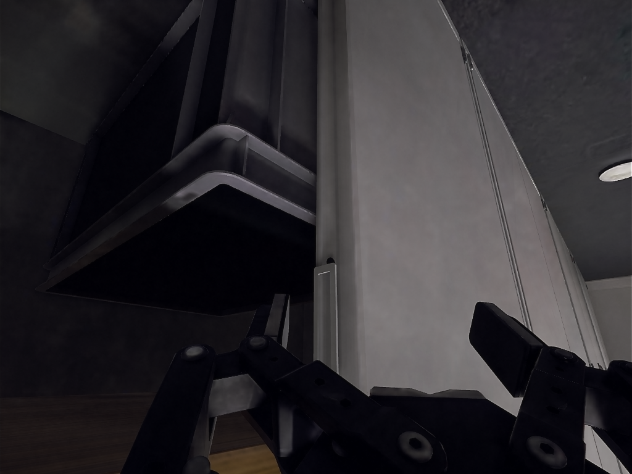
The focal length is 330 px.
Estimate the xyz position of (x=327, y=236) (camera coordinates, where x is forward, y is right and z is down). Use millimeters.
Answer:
(281, 10, -1)

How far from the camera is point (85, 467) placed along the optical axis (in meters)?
0.154

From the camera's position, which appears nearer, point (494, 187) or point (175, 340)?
point (175, 340)

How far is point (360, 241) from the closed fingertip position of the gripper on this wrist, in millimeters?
122

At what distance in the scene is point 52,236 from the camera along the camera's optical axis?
65.6cm

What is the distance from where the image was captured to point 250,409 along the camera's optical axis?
105 millimetres

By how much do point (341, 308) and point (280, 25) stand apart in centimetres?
29.7

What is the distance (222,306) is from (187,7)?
59.6 cm

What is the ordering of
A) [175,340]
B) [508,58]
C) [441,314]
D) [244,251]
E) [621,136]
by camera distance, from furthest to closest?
[621,136], [508,58], [175,340], [244,251], [441,314]

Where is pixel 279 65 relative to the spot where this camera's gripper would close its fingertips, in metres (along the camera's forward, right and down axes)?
(0.155, -0.066, -0.201)

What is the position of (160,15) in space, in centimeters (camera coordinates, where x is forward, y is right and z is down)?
(45.4, -21.5, -30.7)

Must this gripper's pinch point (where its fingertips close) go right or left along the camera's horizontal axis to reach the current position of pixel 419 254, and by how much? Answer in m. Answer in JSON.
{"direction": "right", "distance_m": 0.087}

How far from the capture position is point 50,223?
25.97 inches

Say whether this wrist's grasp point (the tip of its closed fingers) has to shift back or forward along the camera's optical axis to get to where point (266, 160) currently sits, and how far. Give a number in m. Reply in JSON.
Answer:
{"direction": "forward", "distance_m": 0.118}

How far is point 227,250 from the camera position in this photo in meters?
0.427

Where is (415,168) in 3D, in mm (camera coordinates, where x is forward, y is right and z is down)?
(435, 132, -91)

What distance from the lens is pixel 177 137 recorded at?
30.5 cm

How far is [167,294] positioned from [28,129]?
44.1 centimetres

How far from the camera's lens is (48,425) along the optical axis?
26.8 cm

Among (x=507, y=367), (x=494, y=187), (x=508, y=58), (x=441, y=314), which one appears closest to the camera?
(x=507, y=367)

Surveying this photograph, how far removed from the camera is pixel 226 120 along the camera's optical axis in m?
0.266

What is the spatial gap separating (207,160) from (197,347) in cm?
20.4

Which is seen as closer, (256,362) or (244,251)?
(256,362)

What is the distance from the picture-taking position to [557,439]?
0.216 feet

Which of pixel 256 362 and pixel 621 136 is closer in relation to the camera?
pixel 256 362

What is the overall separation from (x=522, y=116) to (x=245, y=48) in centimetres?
146.9

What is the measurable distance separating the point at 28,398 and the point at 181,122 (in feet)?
1.780
